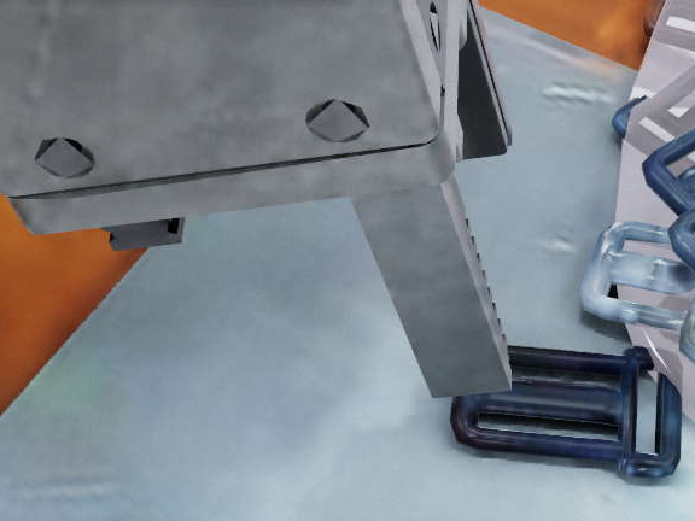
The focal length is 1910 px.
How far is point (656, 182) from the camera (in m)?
0.384
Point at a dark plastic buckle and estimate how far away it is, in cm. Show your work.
Location: (543, 391)
Opposite edges: (451, 411), (681, 411)
Size in pixels = 681 - 451 = 230 px
True size ≈ 4.4 cm
Distance from the camera = focal length * true size / size in pixels = 1910 * 4.4 / 230 = 36.5 cm
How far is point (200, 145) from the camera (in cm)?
17.1
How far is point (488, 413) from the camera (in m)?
0.370
